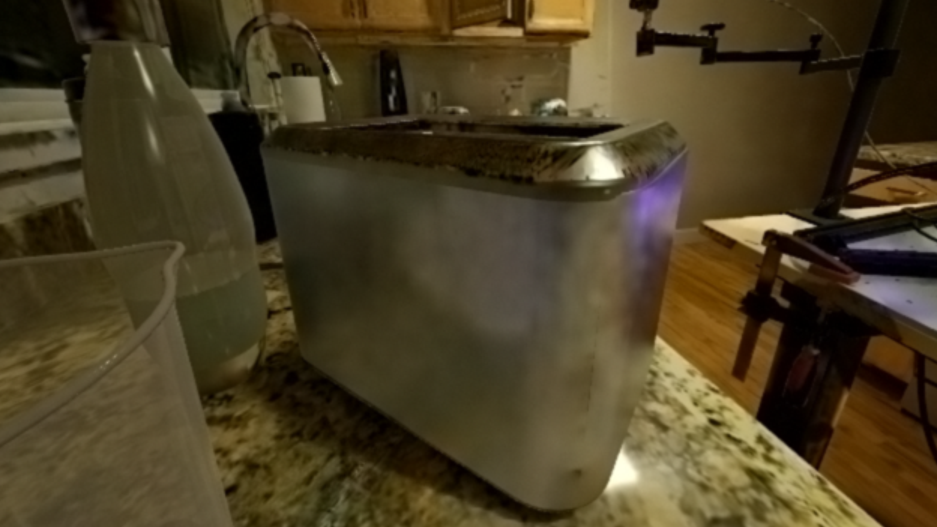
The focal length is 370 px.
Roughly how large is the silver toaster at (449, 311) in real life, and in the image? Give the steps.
True size ≈ 25.0 cm
Endpoints: (291, 309), (658, 315)
Size in pixels = √((658 - 291)² + (315 - 309)²) = 367 px
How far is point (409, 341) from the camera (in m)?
0.210
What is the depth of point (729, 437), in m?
0.246
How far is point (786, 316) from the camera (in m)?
0.513
